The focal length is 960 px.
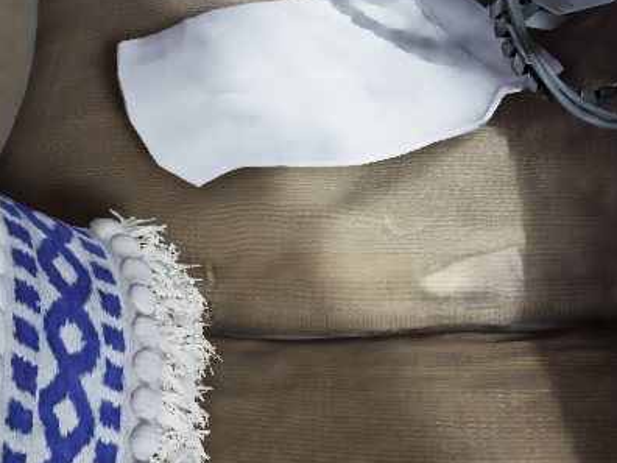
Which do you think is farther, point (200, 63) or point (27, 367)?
point (200, 63)

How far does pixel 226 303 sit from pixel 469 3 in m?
0.32

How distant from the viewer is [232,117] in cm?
70.9

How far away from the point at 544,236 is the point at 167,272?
0.852ft

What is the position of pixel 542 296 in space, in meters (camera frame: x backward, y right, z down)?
(-0.652, 0.162, 0.045)

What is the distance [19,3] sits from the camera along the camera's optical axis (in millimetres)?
793

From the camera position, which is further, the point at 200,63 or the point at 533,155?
the point at 200,63

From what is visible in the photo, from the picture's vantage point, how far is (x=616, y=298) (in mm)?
646

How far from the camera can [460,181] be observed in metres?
0.69

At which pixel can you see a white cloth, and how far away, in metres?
(412,39), 0.773 metres

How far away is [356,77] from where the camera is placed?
2.449ft

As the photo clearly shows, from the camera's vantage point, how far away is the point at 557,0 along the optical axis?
1.539ft

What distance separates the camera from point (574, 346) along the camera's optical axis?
632 mm

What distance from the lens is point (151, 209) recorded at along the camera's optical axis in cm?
71.7

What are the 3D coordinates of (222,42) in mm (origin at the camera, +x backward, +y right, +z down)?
(-767, -69, -151)

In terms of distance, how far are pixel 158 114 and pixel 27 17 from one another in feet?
0.58

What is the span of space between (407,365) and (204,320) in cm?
15.6

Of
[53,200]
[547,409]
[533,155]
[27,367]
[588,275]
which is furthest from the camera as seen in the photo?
[53,200]
